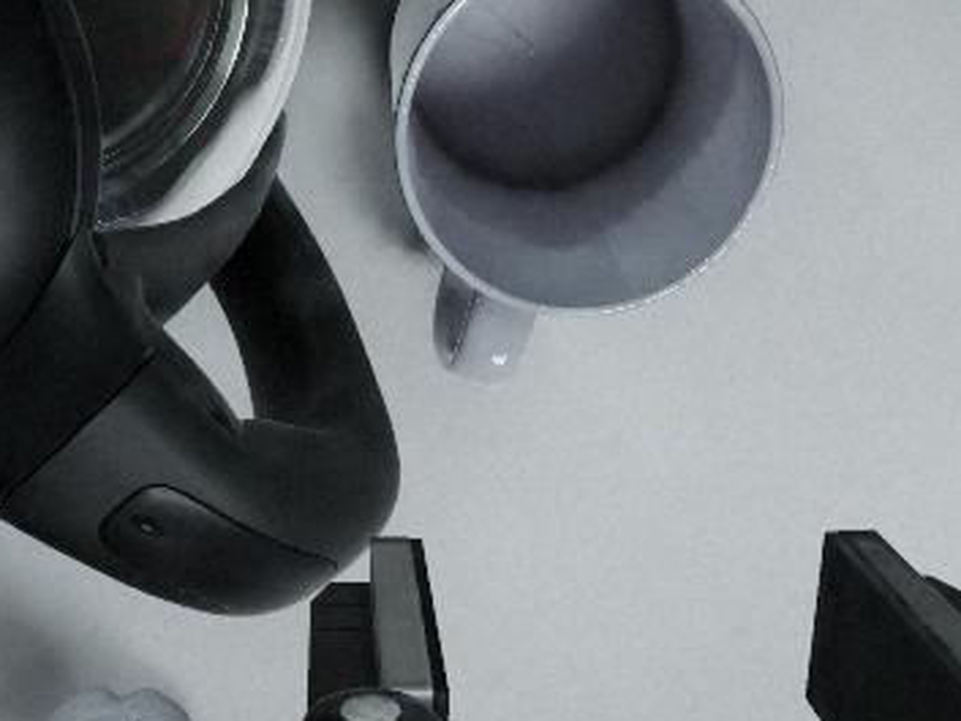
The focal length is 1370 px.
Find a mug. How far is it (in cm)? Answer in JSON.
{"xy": [543, 99], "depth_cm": 40.2}
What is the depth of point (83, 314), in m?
0.21
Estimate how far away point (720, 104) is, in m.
0.35
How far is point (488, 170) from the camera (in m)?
0.41
